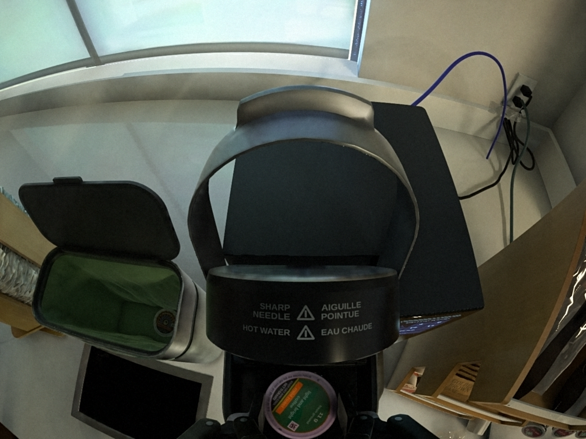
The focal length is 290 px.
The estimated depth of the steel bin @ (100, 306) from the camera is 429 millimeters.
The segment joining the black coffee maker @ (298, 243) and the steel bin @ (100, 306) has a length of 432 millimeters.
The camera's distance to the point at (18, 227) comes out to 360 millimeters.
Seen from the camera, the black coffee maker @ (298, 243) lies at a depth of 212 millimeters.
